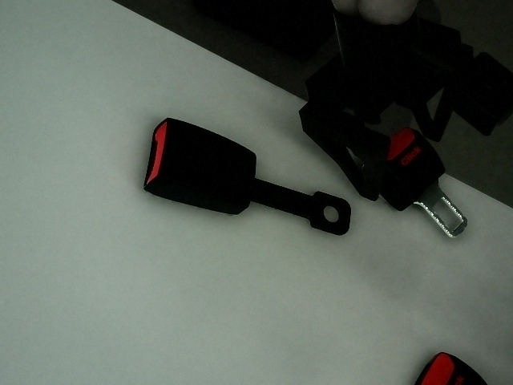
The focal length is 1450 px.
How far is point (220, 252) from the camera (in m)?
1.025
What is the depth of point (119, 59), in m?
1.051
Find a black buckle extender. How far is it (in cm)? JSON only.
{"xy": [403, 167], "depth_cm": 106.8}
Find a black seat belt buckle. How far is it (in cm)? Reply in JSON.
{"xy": [223, 167], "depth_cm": 101.6}
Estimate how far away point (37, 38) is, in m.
1.033
